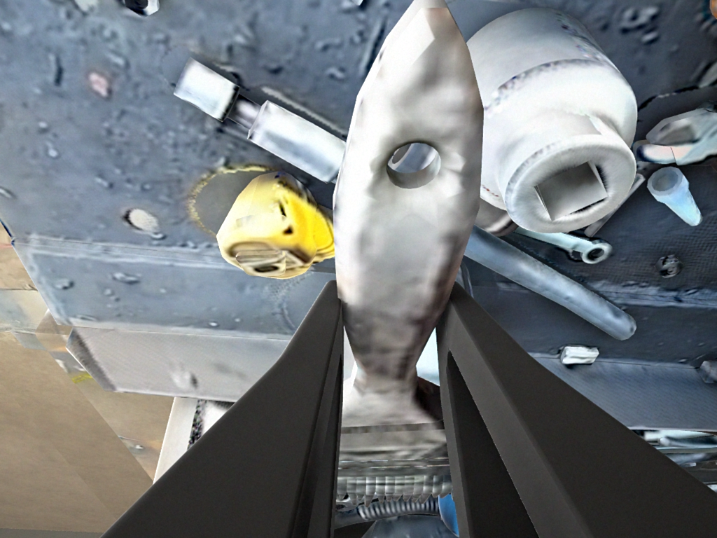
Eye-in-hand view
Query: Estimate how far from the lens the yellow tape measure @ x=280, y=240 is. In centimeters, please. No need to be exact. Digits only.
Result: 24
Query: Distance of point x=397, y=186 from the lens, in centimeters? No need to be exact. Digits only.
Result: 7
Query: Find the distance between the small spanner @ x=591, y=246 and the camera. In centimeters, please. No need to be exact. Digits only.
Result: 28
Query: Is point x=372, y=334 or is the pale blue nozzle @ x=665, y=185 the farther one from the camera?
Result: pale blue nozzle @ x=665, y=185
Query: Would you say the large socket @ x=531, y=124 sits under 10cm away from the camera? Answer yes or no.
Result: No
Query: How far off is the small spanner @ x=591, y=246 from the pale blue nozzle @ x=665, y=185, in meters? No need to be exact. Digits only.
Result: 0.05
